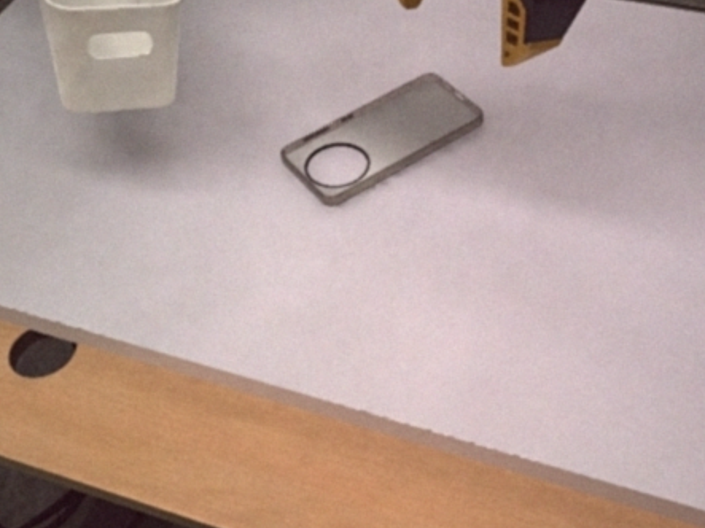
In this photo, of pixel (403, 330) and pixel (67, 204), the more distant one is pixel (67, 204).
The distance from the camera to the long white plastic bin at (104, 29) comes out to 74.6 cm.
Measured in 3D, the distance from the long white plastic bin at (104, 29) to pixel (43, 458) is 30.0 cm.
